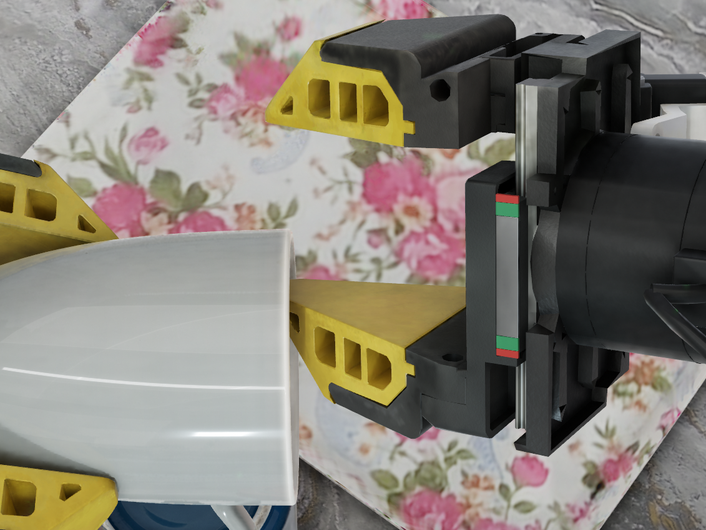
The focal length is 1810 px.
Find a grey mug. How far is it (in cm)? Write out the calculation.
Location: (22, 344)
Edge pixels: (111, 240), (119, 500)
Size in pixels = √((119 − 111)² + (500 − 240)²) = 260 px
Actual size ≈ 7.5 cm
Depth = focal length × actual size / size in pixels = 1810 × 7.5 / 260 = 52.2 cm
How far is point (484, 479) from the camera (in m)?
0.750
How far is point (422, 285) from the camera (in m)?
0.535
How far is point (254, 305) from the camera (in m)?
0.502
